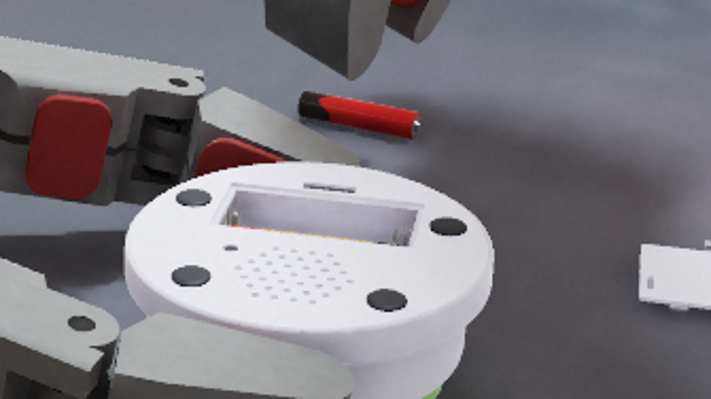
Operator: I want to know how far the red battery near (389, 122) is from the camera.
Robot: 53.5 cm.
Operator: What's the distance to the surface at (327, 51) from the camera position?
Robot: 49.5 cm.
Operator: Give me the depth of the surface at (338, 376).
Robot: 32.7 cm.
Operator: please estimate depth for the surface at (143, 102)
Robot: 43.0 cm.
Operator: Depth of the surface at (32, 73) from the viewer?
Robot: 41.8 cm.
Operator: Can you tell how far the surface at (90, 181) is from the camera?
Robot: 43.0 cm.
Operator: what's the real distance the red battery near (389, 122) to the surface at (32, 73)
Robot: 15.4 cm.
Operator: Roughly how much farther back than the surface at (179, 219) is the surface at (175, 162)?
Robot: 6.1 cm.
